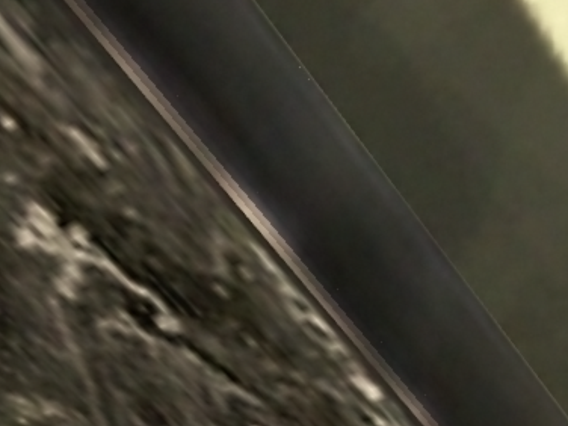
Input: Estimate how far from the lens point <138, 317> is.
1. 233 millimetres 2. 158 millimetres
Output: 1.
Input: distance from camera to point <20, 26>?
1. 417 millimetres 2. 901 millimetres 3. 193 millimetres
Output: 3.
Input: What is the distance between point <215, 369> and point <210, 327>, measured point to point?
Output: 13 millimetres
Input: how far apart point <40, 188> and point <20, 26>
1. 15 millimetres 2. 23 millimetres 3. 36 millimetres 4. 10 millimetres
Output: 3.
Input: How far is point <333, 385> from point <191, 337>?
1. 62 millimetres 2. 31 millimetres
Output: 2.
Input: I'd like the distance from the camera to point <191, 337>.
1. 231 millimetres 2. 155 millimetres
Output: 1.
